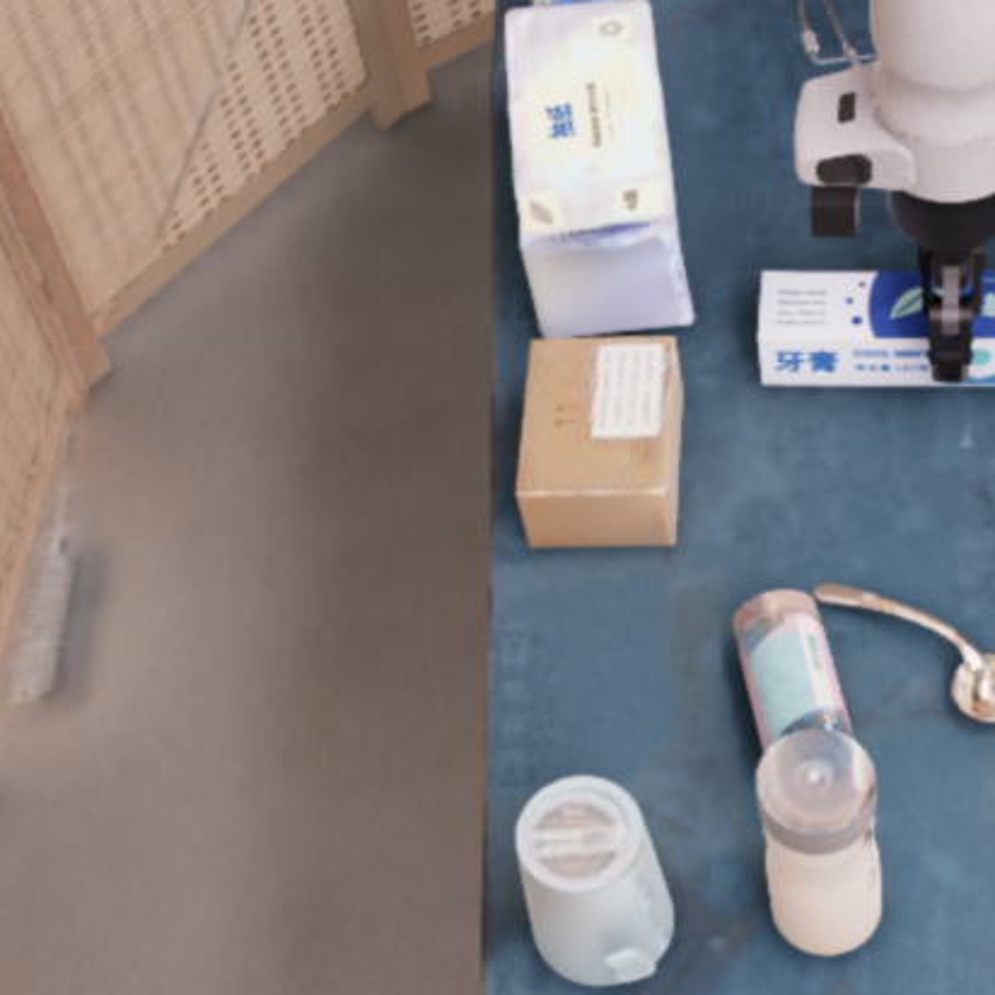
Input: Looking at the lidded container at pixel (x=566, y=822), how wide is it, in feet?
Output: 0.2 feet
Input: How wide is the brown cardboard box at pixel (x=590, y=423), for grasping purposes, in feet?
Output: 0.3 feet
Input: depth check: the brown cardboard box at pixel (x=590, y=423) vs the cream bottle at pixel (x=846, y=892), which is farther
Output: The brown cardboard box
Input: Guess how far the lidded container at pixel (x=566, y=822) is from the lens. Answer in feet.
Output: 3.9 feet
